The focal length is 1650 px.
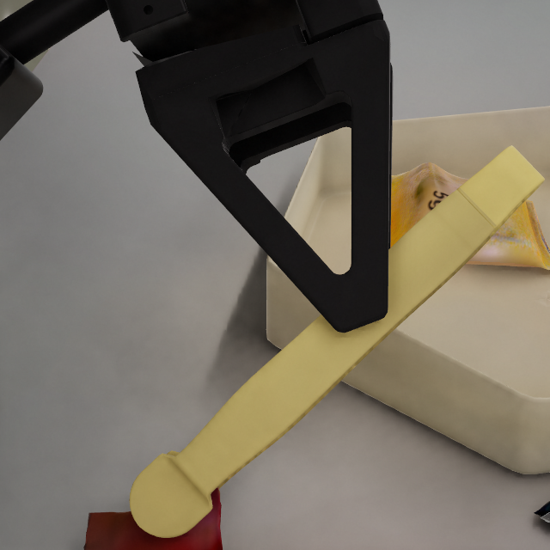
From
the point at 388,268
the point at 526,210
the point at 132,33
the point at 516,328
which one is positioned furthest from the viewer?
the point at 526,210

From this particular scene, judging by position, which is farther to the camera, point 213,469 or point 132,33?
point 213,469

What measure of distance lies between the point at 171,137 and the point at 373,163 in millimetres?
54

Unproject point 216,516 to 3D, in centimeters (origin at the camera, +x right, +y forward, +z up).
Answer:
(-1.6, 45.7, -6.7)

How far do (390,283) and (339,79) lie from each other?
0.189ft

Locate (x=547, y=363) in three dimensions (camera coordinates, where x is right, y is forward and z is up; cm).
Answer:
(9.7, 58.6, -3.1)

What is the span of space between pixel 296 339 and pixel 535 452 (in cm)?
11.6

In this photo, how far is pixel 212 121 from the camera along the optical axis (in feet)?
1.428

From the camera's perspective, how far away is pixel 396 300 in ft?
1.473

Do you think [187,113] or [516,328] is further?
[516,328]

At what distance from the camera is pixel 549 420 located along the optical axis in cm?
51.9

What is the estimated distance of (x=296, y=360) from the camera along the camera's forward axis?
0.450 meters

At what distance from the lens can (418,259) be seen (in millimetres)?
449

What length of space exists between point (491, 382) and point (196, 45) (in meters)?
0.142

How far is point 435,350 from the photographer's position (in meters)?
0.533

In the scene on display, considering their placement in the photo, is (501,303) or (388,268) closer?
(388,268)

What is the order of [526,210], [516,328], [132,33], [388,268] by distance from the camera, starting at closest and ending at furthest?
1. [132,33]
2. [388,268]
3. [516,328]
4. [526,210]

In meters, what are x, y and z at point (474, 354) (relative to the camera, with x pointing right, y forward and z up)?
(0.071, 0.588, -0.028)

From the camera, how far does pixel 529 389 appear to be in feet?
1.873

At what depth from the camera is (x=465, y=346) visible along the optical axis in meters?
0.592

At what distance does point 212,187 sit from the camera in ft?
1.444

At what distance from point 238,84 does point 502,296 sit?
22.1cm

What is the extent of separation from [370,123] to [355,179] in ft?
0.051
